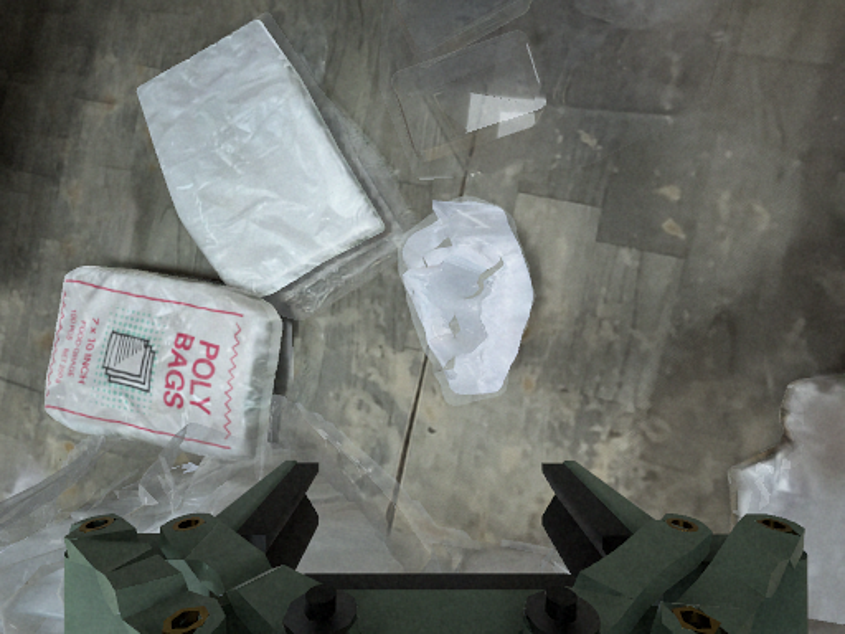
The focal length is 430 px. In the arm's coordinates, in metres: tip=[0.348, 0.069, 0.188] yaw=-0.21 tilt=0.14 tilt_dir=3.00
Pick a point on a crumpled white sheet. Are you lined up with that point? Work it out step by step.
Crumpled white sheet: at (482, 296)
Spot straight below the gripper: (456, 395)
Gap right in the picture ≈ 0.020 m
Gap up in the picture ≈ 0.076 m
Picture right, in the arm's axes = (cos(yaw), sin(yaw)) = (cos(-0.21), sin(-0.21)) = (0.978, -0.208)
Picture up, in the arm's axes = (-sin(yaw), cos(yaw)) = (0.208, 0.978)
Move = gap right × picture right + gap up × picture up = 0.020 × (0.978, -0.208) + 0.076 × (0.208, 0.978) = (0.035, 0.070) m
Target = tip + move = (0.348, 0.069) + (0.035, 0.070) = (0.383, 0.139) m
Length of the move = √(0.035² + 0.070²) = 0.078 m
Lined up (within 0.02 m)? 0.078 ≥ 0.02, so no
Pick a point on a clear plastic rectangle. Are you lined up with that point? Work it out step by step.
Clear plastic rectangle: at (482, 93)
Spot straight below the gripper: (456, 395)
Gap right in the picture ≈ 0.020 m
Gap up in the picture ≈ 0.255 m
Picture right, in the arm's axes = (cos(yaw), sin(yaw)) = (cos(-0.21), sin(-0.21)) = (0.978, -0.208)
Picture up, in the arm's axes = (-sin(yaw), cos(yaw)) = (0.208, 0.978)
Move = gap right × picture right + gap up × picture up = 0.020 × (0.978, -0.208) + 0.255 × (0.208, 0.978) = (0.073, 0.245) m
Target = tip + move = (0.348, 0.069) + (0.073, 0.245) = (0.421, 0.314) m
Length of the move = √(0.073² + 0.245²) = 0.256 m
Lined up (within 0.02 m)? 0.256 ≥ 0.02, so no
